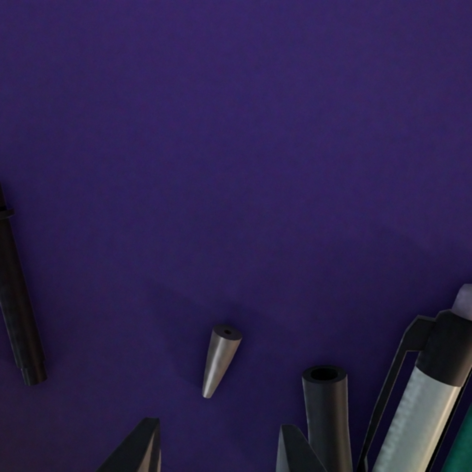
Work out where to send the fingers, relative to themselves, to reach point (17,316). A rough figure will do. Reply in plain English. The fingertips need to go 5 centimeters left, 1 centimeter up and 3 centimeters forward.
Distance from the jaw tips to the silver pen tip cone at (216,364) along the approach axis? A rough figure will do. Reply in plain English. Roughly 3 centimeters.
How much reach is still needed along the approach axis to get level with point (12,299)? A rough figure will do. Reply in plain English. Point (12,299): 3 centimeters.
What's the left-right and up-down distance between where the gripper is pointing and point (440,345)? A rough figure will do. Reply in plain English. That's 5 centimeters right and 0 centimeters up.
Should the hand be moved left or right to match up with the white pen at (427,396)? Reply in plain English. My answer: right.
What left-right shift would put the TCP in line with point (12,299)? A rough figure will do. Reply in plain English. About 5 centimeters left, I think.
